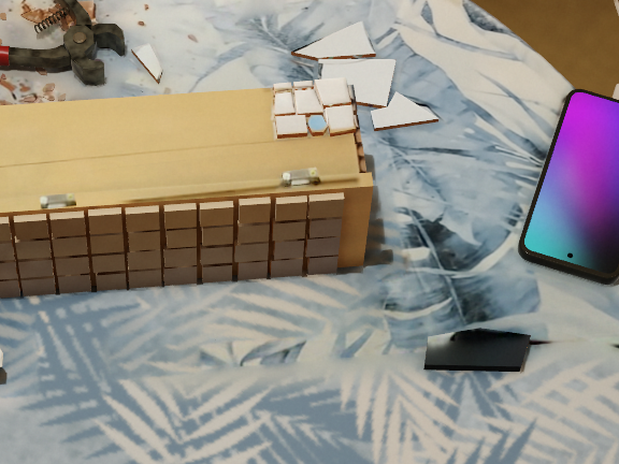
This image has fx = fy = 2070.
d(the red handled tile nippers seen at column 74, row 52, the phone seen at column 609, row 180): 0.41 m.
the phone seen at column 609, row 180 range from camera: 1.52 m.
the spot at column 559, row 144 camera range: 1.54 m.
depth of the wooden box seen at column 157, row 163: 1.40 m.
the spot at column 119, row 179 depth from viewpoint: 1.39 m.
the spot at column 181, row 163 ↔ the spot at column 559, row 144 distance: 0.30 m.
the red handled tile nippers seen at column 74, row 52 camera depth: 1.55 m.
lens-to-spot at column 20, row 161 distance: 1.40 m.
